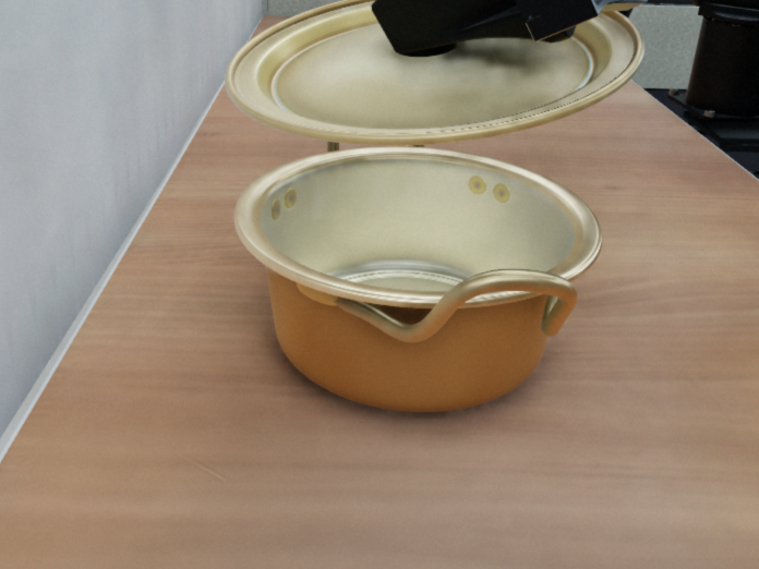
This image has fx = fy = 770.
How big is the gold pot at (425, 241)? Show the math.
Real size ~ 12.8 cm
Edge pixels: (249, 252), (575, 304)
Size in pixels = sqrt((575 - 249)**2 + (304 - 252)**2) = 330 px
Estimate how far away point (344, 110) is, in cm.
28.8
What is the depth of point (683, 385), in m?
0.355
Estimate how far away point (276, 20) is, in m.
1.118
